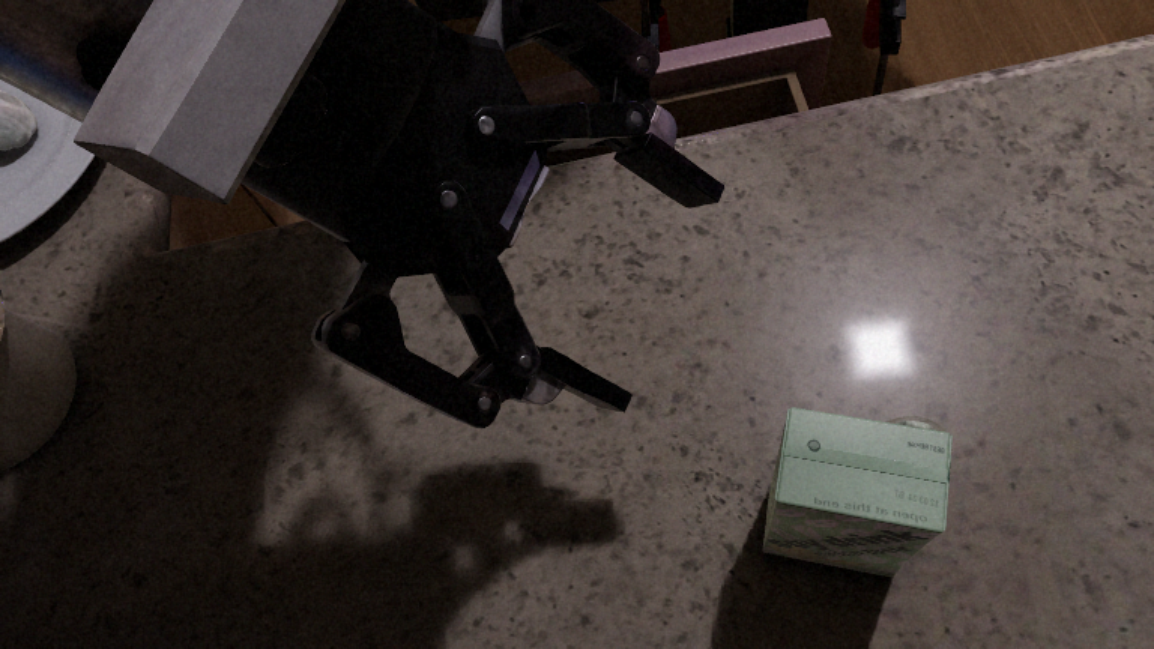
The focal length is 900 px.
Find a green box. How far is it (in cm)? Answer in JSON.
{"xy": [900, 463], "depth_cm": 34.7}
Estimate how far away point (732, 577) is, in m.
0.441
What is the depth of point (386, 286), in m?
0.280
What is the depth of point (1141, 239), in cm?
48.7
